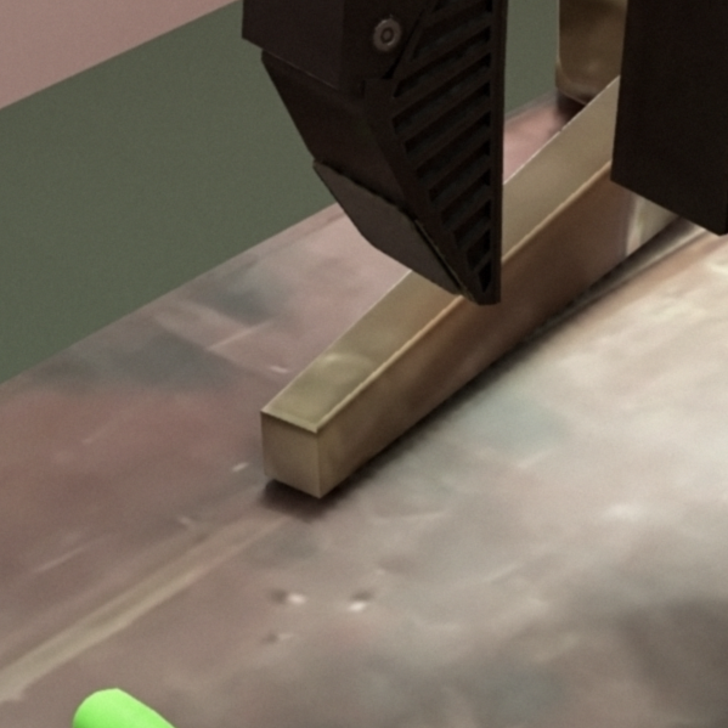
<question>From the camera's point of view, is the spot at pixel x=162, y=690 more than 110 cm away?
A) Yes
B) No</question>
<answer>B</answer>
<question>What depth does the camera see the spot at pixel x=582, y=622 at?
A) 44.4 cm
B) 13.0 cm
C) 7.0 cm
D) 24.0 cm</question>
<answer>A</answer>
<question>Is the distance from the camera to the spot at pixel x=231, y=404 greater than the distance to the spot at pixel x=491, y=134?
A) Yes
B) No</question>
<answer>A</answer>
<question>Tell me how far into the scene the spot at pixel x=442, y=460 sits, measured from the camera.
A) 147.4 cm
B) 49.0 cm
C) 70.7 cm
D) 102.1 cm</question>
<answer>B</answer>
<question>How far away from the viewer does the spot at pixel x=614, y=541 sit?
A) 46.4 cm
B) 21.8 cm</question>
<answer>A</answer>
